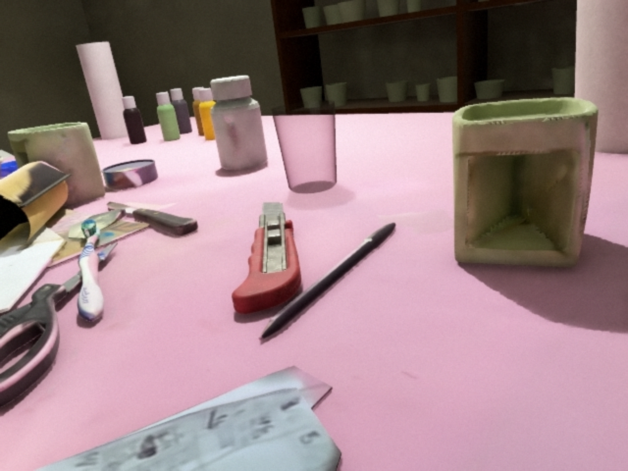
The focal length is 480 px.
From the viewpoint of this photo, the yellow sandpaper roll at (28, 199) is 44.9 centimetres away.
In the comparison between the red utility knife at (271, 261) and the translucent cup at (292, 123), the closer to the camera is the red utility knife.
In the depth comparison of the spot at (24, 388) and the pale green container at (507, 209), the closer one is the spot at (24, 388).
The actual distance between the red utility knife at (271, 261) and the yellow sandpaper roll at (28, 199) is close to 26.8 centimetres.
Between the spot at (256, 431) and the spot at (51, 149), the one that comes first in depth is the spot at (256, 431).
Comparing the spot at (31, 223) and the spot at (188, 469), the smaller distance from the camera belongs to the spot at (188, 469).
